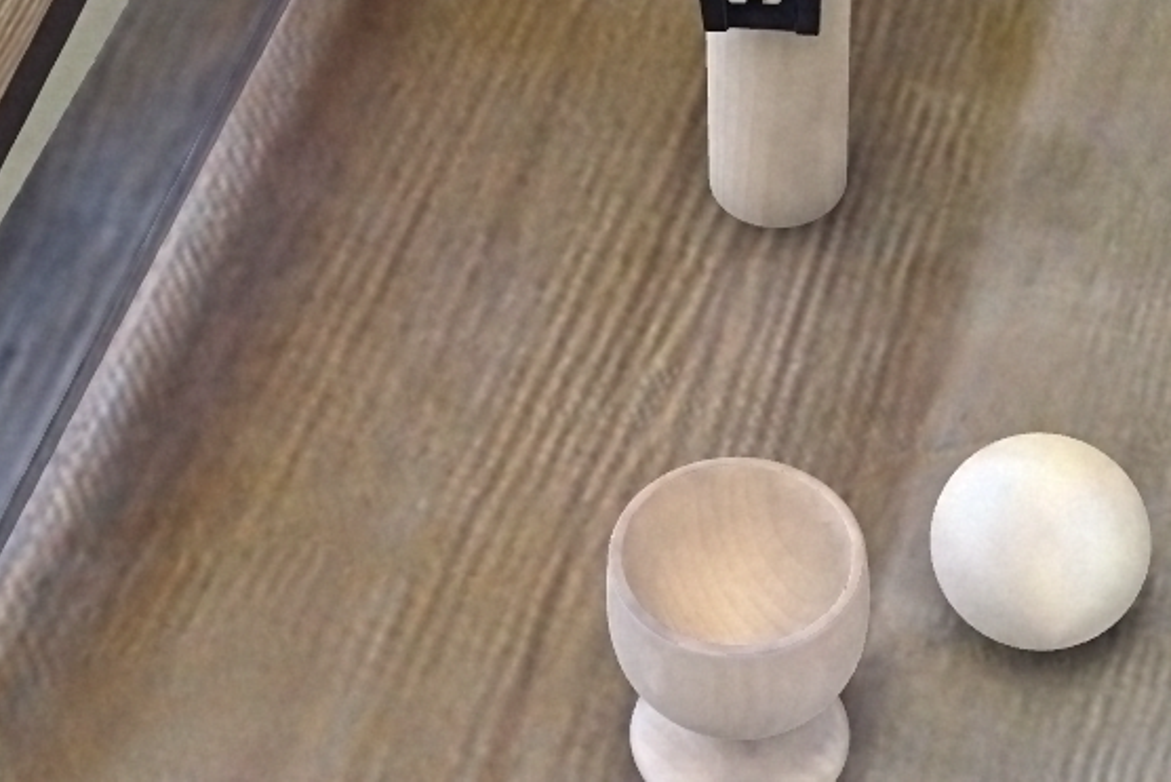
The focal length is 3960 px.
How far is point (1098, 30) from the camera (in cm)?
89.5
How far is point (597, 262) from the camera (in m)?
0.858
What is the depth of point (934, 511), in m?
0.804
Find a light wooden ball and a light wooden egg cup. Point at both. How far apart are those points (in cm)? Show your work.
Light wooden ball: pixel (1068, 557), depth ≈ 74.9 cm
Light wooden egg cup: pixel (717, 574), depth ≈ 75.4 cm
Gap in the image plane ≈ 6.6 cm
Depth gap = 75.4 − 74.9 = 0.5 cm
Distance = √(gap in the image plane² + depth gap²) = √(6.6² + 0.5²) = 6.6 cm
